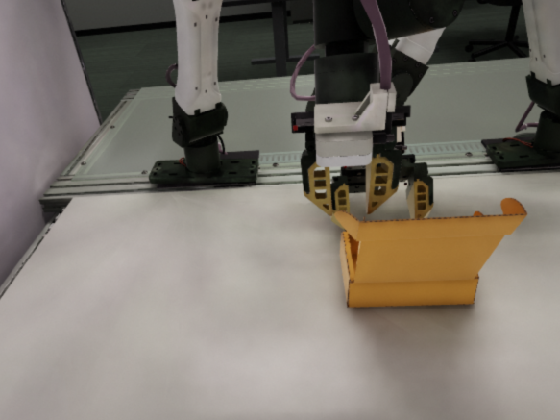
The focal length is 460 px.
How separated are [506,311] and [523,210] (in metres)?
0.18

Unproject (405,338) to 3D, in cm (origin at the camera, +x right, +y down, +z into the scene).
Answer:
(14.1, 14.5, 51.8)

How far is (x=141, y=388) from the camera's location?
0.48 meters

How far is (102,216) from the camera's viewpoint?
77.3 cm

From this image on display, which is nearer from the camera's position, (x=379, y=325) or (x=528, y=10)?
(x=379, y=325)

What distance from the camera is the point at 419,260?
1.615 feet

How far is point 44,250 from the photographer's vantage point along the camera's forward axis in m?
0.70

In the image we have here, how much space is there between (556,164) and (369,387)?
0.56 m

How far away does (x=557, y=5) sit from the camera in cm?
65.5

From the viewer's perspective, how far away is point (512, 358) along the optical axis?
0.49 metres

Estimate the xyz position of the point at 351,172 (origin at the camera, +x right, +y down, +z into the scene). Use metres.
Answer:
(0.103, -0.054, 0.681)

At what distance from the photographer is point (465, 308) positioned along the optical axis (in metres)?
0.55

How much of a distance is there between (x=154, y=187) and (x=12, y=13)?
389mm

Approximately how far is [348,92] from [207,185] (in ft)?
1.57

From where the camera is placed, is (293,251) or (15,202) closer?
(293,251)

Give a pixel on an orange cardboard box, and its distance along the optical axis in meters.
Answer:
(408, 254), 0.479 meters

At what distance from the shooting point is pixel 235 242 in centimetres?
68.7

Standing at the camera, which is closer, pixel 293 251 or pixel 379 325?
pixel 379 325
